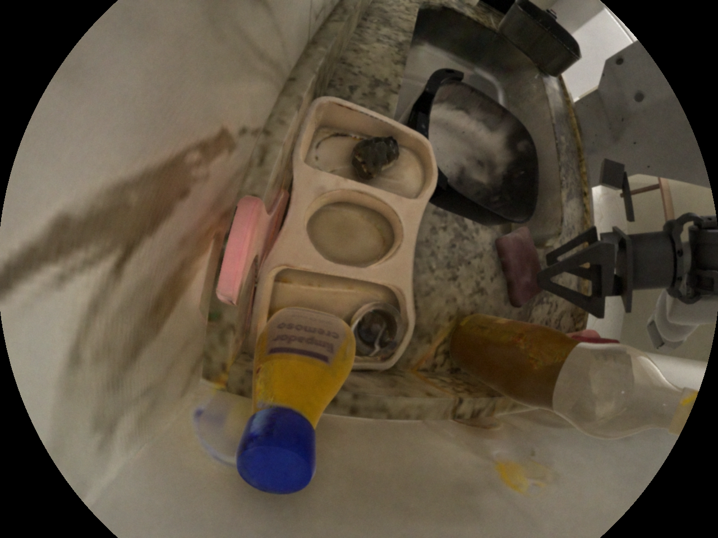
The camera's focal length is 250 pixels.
How much distance separates the camera from the yellow bottle located at <304, 338>? A rough figure will do. 0.14 meters
In the actual world, the purple sponge located at <513, 255> is how far from the spot at pixel <237, 300>? A rough figure will do. 0.29 meters
From the camera, how far is the pink block located at <246, 226>? A rough figure will do. 0.11 meters
Is the purple sponge located at <513, 255> nearer the camera than the spot at pixel <490, 106>, or is it the reverse? the purple sponge located at <513, 255>
From where this photo was taken, how far away is the dark steel wool located at <367, 162>? A rough figure will do. 0.23 meters
in the picture how much farther away the dark grey container located at <514, 33> is than the spot at pixel <237, 300>
A rough figure will do. 0.17 meters
Tell me the distance from the viewpoint to the spot at pixel <403, 177>. A rough figure will do. 0.26 meters
